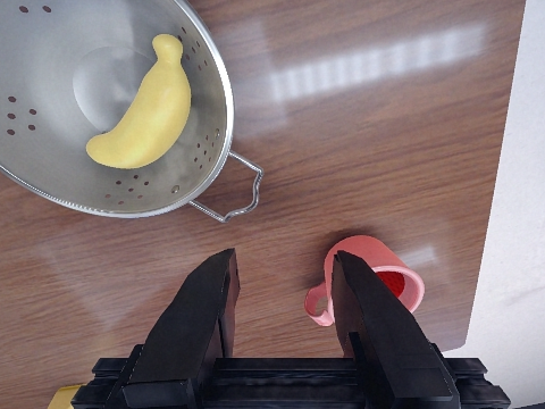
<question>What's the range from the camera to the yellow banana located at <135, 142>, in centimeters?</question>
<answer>10.8 centimeters</answer>
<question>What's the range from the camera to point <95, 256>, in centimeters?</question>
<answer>17.4 centimeters</answer>
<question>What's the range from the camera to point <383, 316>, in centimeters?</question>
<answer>6.3 centimeters</answer>
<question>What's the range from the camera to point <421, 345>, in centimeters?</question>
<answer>5.5 centimeters</answer>
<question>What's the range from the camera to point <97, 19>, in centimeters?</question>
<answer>10.0 centimeters</answer>
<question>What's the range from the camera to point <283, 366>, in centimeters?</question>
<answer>6.0 centimeters</answer>
